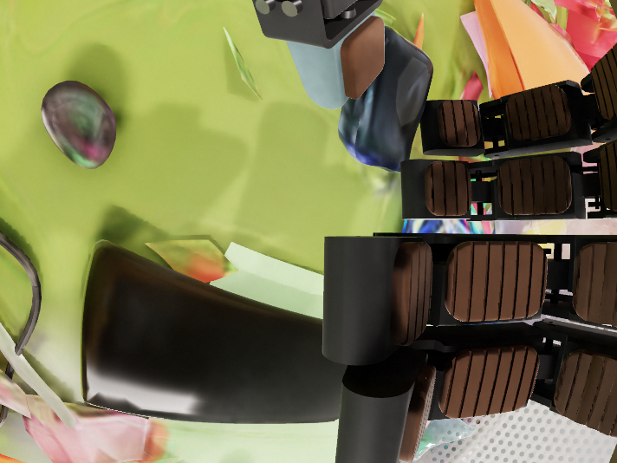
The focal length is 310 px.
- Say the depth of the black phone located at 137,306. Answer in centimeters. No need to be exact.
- The distance between the lens and the black phone located at 137,306 is 10 centimeters.
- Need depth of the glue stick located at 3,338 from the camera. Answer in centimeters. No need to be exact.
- The glue stick located at 3,338 sits 8 centimeters from the camera.
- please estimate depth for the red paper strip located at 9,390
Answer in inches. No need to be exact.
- The red paper strip located at 9,390 is at a depth of 3 inches.
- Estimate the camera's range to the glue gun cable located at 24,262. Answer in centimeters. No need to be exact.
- In this image, the depth of the glue gun cable located at 24,262 is roughly 8 centimeters.
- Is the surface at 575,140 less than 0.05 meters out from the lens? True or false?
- False.
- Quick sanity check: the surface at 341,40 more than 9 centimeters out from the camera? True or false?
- False.
